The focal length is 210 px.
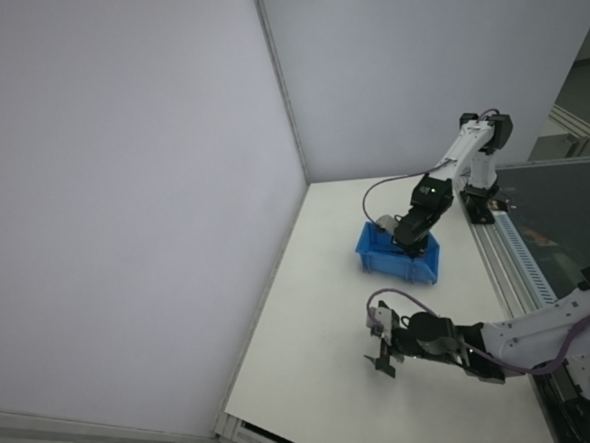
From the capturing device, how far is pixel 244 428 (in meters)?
0.554

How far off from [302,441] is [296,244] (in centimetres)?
63.0

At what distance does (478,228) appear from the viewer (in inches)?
31.13

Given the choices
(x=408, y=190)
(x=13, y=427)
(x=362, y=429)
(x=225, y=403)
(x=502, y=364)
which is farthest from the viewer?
(x=408, y=190)

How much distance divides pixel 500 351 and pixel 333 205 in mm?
819

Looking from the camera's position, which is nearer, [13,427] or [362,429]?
[13,427]

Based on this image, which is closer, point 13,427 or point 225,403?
point 13,427

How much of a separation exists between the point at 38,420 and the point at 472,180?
1139mm

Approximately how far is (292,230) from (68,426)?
34.08 inches

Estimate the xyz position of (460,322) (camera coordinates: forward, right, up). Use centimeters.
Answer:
(59.0, 45.4, -27.9)

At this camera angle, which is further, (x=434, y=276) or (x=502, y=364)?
(x=434, y=276)

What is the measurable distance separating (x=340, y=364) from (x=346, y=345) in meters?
0.052

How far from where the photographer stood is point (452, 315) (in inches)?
23.90

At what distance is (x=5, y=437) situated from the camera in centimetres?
24.8

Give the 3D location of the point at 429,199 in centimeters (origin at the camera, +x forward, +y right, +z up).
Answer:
(52.9, 33.2, 5.5)

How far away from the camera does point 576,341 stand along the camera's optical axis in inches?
10.77

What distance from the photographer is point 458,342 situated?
0.386m

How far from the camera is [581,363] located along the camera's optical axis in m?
0.353

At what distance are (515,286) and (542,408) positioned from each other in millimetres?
291

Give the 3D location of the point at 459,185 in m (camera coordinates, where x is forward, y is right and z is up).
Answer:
(0.973, 0.744, 0.160)

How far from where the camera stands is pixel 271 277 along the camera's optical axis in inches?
35.16

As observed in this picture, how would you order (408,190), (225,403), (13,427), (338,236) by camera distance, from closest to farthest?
(13,427), (225,403), (338,236), (408,190)

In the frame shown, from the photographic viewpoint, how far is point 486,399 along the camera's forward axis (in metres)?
0.474
